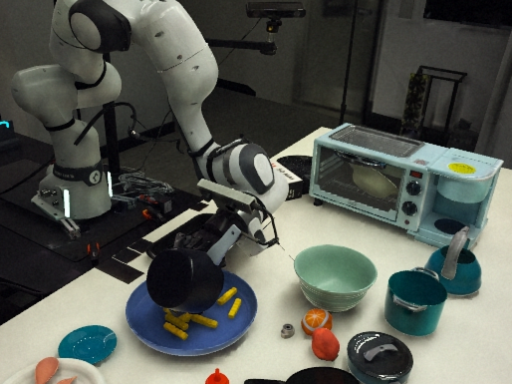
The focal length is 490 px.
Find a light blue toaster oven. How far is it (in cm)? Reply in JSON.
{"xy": [409, 200], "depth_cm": 121.8}
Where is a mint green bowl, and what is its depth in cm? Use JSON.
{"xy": [351, 276], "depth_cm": 104.4}
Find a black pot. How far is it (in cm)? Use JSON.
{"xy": [175, 279], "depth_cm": 81.9}
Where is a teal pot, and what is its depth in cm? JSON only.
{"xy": [417, 307], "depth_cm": 89.0}
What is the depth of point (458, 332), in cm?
95.6
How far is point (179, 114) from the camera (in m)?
1.01
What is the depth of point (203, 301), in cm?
84.3
